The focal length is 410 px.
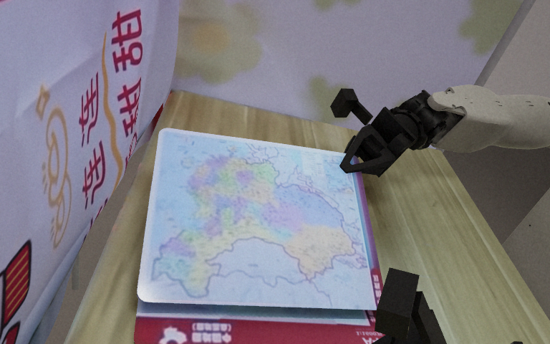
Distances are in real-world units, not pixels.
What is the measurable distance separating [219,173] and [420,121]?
13.19 inches

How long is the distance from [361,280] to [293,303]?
93mm

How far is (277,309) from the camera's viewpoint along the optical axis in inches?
18.20

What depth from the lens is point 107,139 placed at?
48.9cm

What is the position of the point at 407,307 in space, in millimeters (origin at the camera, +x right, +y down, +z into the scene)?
(91, 92, 282)

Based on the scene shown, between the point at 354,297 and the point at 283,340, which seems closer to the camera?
the point at 283,340

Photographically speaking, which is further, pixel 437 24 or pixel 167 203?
pixel 437 24

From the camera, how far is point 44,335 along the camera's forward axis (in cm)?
44.8

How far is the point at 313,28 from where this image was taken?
0.779 metres

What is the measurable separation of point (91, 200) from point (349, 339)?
33.2 cm

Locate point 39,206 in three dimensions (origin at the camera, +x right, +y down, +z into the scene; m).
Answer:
(-0.177, 0.025, 0.308)

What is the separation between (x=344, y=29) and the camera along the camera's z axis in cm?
78.2

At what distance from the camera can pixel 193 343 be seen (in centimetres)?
40.3

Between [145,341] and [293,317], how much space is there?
159 mm

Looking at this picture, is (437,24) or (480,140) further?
(437,24)

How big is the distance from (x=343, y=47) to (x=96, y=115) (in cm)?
51.7

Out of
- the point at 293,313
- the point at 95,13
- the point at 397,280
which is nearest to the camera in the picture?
the point at 397,280

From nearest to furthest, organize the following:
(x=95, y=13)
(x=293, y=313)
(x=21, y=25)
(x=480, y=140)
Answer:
(x=21, y=25) < (x=95, y=13) < (x=293, y=313) < (x=480, y=140)

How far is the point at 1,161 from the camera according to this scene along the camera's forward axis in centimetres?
23.4

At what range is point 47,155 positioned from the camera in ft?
1.036

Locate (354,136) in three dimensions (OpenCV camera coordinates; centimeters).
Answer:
(12.2, -5.4, 62.8)

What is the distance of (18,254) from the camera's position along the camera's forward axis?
0.291 metres

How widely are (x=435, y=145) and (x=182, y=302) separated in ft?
1.727
